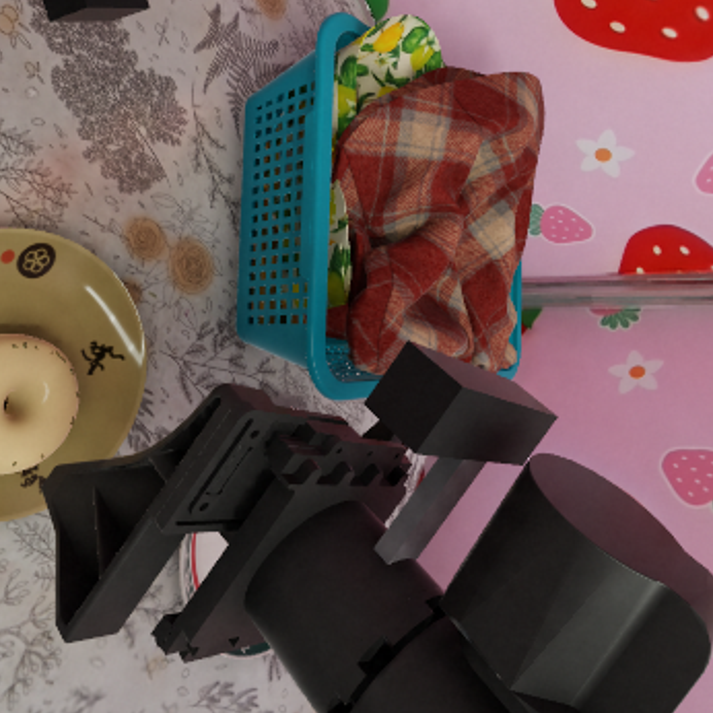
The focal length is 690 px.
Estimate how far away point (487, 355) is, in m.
0.574
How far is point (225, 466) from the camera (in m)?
0.226
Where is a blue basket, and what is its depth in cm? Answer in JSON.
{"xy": [314, 349], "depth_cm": 43.5}
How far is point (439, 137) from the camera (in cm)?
47.4
